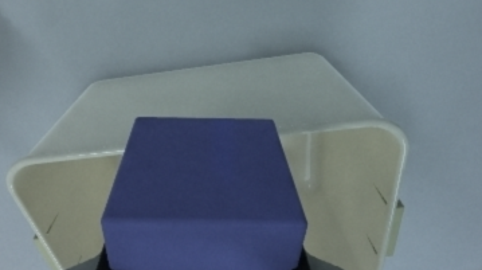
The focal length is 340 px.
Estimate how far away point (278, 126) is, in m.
0.192
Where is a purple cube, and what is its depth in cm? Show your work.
Pixel: (202, 234)
Edge pixels: (101, 224), (307, 224)
Apparent size = 307 - 101 = 206 px
Actual size ~ 5.9 cm
Distance from the camera = focal length * actual size / apparent size = 340 * 5.9 / 206 = 9.7 cm
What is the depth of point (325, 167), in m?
0.340
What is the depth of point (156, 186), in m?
0.108
